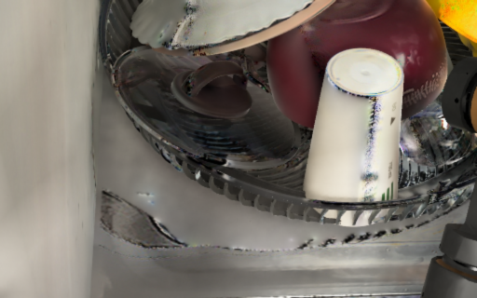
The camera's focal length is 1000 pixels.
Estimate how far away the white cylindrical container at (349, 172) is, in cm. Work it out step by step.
Physical size ~ 7.3 cm
Opposite edges: (314, 123), (400, 127)
Size in pixels = sqrt((400 - 314)**2 + (127 - 123)**2) = 86 px
Depth = focal length * physical size / size in pixels = 1000 * 7.3 / 86 = 84.9 cm
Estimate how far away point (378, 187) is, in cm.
88.3
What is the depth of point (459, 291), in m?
0.654
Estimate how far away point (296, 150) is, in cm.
94.6
